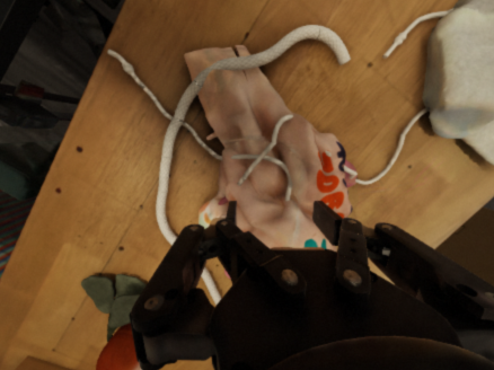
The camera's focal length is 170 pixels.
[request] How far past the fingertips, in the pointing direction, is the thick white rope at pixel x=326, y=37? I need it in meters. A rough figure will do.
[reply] 0.08 meters forward.
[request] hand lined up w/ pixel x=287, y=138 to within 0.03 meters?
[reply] no
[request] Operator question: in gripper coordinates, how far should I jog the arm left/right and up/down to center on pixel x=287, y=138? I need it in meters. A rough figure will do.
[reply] To center pixel x=287, y=138 on the tool axis, the gripper moves 0.02 meters to the right and 0.07 meters up.
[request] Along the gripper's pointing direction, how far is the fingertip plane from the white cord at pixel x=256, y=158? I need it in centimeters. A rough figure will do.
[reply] About 4 centimeters.
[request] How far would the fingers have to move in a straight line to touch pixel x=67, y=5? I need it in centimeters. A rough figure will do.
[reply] The fingertips are 35 centimeters from pixel x=67, y=5.
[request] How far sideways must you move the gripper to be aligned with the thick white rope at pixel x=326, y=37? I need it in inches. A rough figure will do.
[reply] 3 inches to the right to line up with the thick white rope at pixel x=326, y=37.
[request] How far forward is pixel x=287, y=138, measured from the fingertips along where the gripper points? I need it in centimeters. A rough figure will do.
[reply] 4 centimeters forward.
